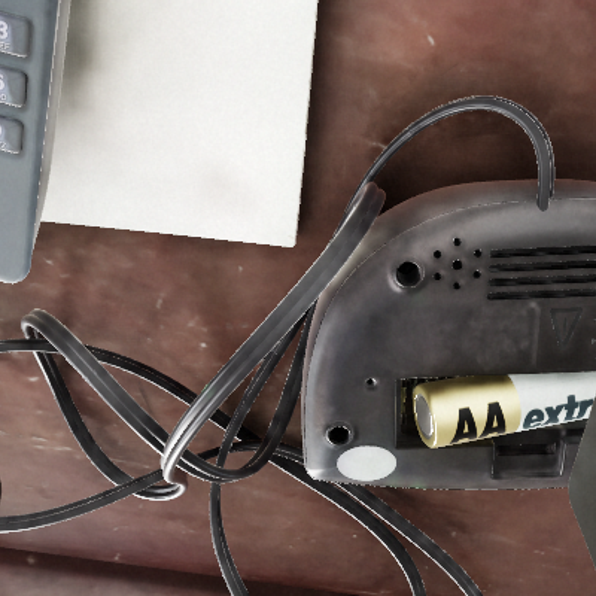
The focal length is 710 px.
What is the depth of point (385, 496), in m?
0.23
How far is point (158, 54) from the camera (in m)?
0.15
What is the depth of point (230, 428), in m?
0.20
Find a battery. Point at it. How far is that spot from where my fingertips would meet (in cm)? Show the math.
Where the fingertips would meet: at (287, 390), depth ~ 8.0 cm
Battery: at (437, 411), depth ~ 14.5 cm
Forward = object depth - fingertip depth = 14.5 - 8.0 = 6.5 cm
Right of the fingertips ~ 3.0 cm
Down from the fingertips ~ 1.3 cm
Total distance = sqrt(forward**2 + right**2 + down**2) = sqrt(6.5**2 + 3.0**2 + 1.3**2) = 7.3 cm
